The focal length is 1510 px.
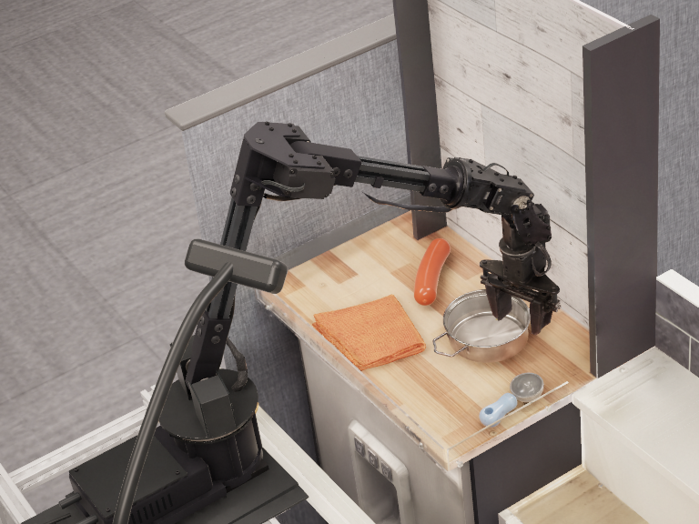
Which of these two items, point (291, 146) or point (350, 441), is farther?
point (350, 441)

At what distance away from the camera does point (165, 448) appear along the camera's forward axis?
1556 mm

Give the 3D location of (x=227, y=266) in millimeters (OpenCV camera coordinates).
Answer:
(-102, 3, 1272)

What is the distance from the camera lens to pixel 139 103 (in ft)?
11.279

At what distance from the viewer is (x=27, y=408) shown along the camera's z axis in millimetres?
2640

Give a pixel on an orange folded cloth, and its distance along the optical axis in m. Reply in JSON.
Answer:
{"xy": [382, 326], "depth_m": 1.755}

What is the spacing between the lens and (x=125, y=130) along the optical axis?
3350mm

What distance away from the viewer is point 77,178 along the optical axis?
10.546 feet

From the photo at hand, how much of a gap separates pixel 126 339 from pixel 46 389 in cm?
17.7

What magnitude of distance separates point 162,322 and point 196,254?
59.95 inches

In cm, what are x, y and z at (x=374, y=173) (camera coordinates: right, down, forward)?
(2.5, -8.7, 148.1)

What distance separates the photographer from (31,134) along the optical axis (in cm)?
338.3

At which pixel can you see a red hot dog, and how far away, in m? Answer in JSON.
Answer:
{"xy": [426, 273], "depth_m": 1.794}

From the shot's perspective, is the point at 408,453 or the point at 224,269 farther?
the point at 408,453

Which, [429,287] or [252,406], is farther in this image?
[429,287]

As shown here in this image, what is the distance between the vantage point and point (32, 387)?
8.812 ft

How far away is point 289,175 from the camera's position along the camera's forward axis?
138.6 centimetres

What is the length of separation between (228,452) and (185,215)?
61.29 inches

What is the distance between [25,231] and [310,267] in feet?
4.434
